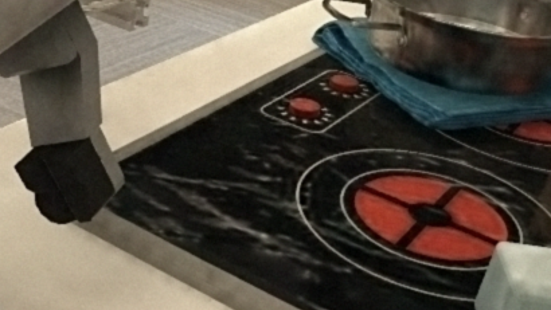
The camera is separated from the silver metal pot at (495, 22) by 41.1 centimetres.
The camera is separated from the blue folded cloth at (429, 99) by 33.2 centimetres.
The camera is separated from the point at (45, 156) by 17.7 centimetres.
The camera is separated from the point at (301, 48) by 40.1 centimetres.
